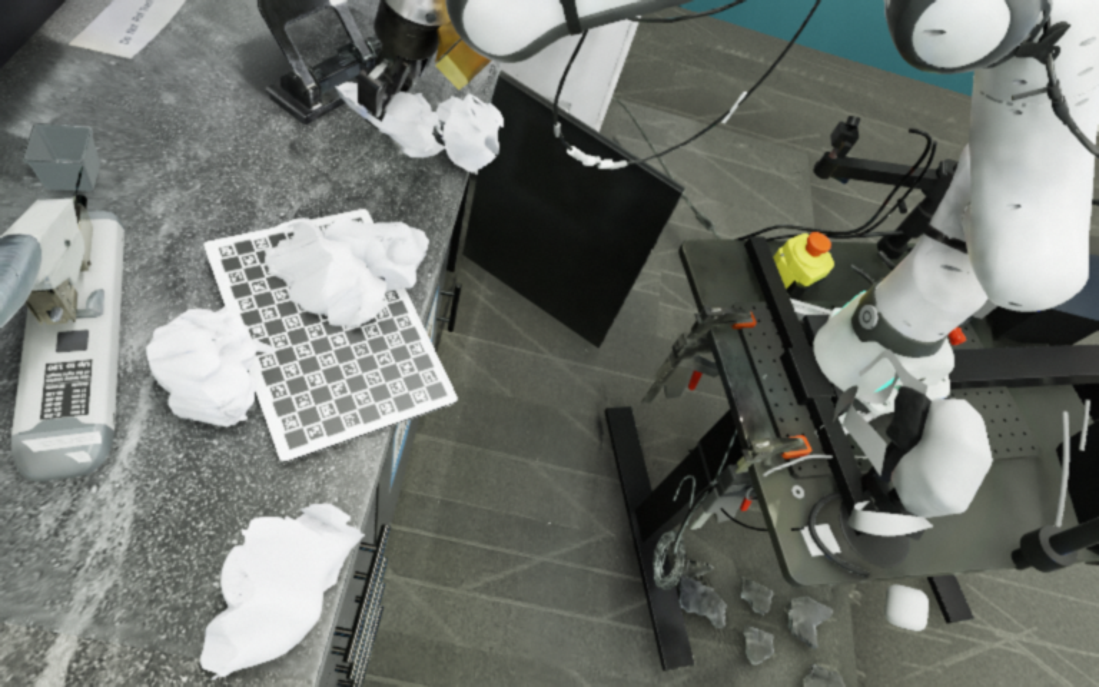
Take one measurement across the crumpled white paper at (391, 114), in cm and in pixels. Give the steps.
Real span ≈ 6.0 cm
Opposite edges: (379, 129), (410, 93)
Span in pixels = √((410 - 379)² + (129 - 93)²) = 48 px
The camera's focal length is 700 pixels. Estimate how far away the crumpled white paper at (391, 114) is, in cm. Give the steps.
Depth = focal length × real span / span in pixels = 700 × 6.0 / 48 = 87.5 cm
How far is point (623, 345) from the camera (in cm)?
198.4
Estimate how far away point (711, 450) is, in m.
1.31
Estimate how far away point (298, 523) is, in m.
0.66
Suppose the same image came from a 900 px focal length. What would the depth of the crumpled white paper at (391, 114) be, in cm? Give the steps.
Depth = focal length × real span / span in pixels = 900 × 6.0 / 48 = 112.5 cm
